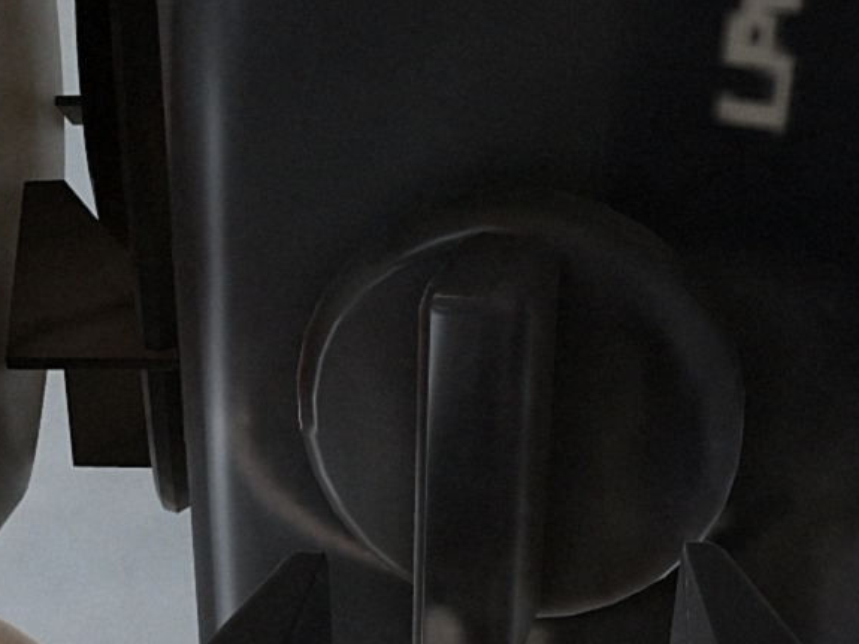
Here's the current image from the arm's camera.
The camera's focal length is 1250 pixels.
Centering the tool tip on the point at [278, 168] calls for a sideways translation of 27mm left.
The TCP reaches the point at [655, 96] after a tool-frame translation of 15mm right, 30mm up and 43mm forward.
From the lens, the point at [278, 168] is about 141mm away.
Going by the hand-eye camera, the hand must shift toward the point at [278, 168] up.
